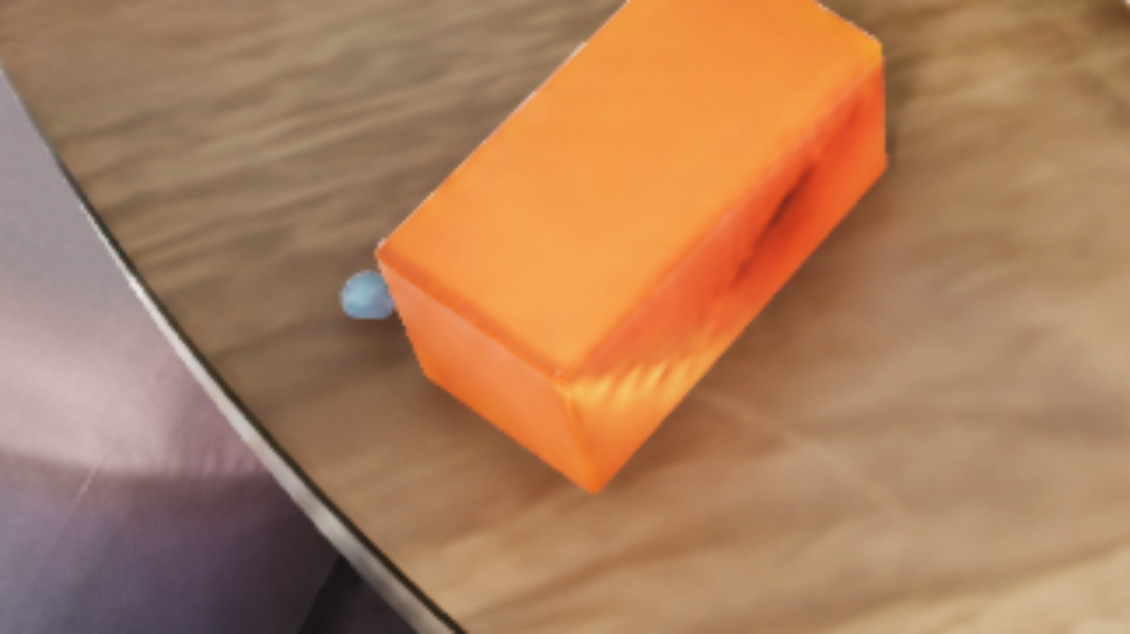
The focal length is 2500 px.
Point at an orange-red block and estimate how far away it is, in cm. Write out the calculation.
Pixel: (666, 190)
Opposite edges: (462, 399), (815, 2)
Size in the image = √((815 - 462)² + (399 - 2)²) = 531 px
True size ≈ 6.4 cm
Depth = focal length · true size / size in the image = 2500 · 6.4 / 531 = 30.1 cm
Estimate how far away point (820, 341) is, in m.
0.32
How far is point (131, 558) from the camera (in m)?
1.11
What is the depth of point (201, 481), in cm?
114.1
